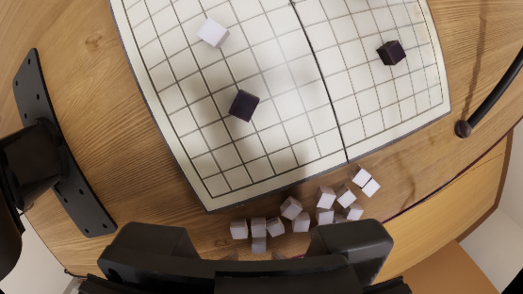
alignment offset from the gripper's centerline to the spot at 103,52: 105 millimetres to the left, 155 millimetres up.
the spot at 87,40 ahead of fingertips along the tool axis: 17 millimetres.
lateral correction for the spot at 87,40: Left.
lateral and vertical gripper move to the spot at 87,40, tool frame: 123 millimetres to the left, 167 millimetres up.
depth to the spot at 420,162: 135 millimetres.
